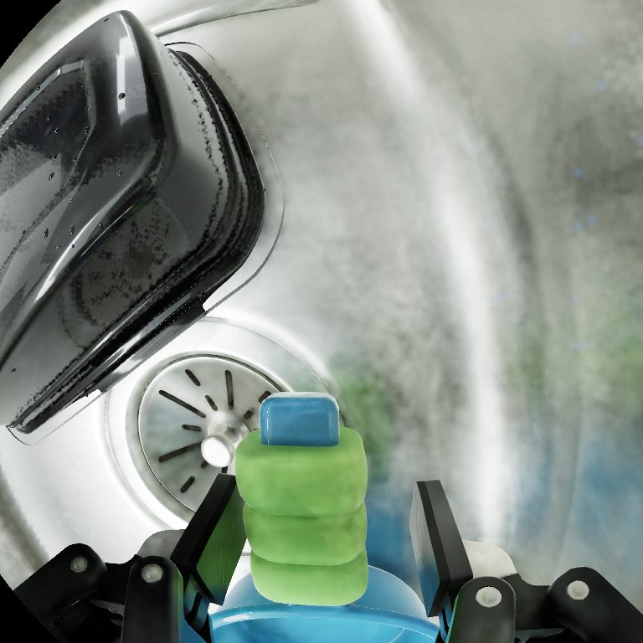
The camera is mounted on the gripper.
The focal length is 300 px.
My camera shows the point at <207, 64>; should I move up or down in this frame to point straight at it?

Up.

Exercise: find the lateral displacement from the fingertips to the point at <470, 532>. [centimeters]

6.3 centimeters right.

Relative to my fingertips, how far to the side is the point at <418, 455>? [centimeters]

3.3 centimeters right.

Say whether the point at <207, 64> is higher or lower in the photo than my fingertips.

Higher.

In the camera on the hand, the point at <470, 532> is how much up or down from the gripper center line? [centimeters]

4.7 centimeters down.

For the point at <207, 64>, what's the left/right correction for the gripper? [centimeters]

6.1 centimeters left.

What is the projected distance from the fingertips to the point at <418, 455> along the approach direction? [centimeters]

2.3 centimeters.

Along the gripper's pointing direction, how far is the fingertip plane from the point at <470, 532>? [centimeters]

1.6 centimeters.

